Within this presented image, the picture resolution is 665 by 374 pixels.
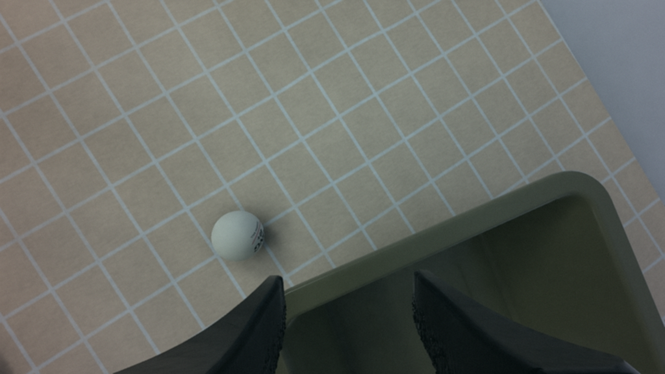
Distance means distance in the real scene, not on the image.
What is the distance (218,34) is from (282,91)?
76 mm

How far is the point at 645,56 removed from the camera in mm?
243

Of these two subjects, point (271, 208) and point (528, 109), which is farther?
point (528, 109)

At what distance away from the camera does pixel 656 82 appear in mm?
245

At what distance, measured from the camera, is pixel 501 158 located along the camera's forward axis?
10.78 inches

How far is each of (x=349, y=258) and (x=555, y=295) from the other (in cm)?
16.7

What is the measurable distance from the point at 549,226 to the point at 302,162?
202mm

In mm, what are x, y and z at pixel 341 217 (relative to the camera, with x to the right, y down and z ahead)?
(8, 28, 253)

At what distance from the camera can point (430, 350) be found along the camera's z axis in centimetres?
10.3

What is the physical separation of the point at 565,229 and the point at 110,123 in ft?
1.206

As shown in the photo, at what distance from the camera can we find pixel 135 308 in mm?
229

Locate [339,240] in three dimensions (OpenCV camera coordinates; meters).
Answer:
(0.006, 0.049, 0.251)

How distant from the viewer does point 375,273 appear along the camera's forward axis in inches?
6.32

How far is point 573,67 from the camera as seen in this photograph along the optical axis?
28.9 centimetres

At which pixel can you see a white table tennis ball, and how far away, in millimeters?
(239,242), 204 millimeters

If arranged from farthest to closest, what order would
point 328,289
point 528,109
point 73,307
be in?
point 528,109, point 73,307, point 328,289

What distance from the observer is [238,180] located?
9.63 inches

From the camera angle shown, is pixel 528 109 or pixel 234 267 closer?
pixel 234 267
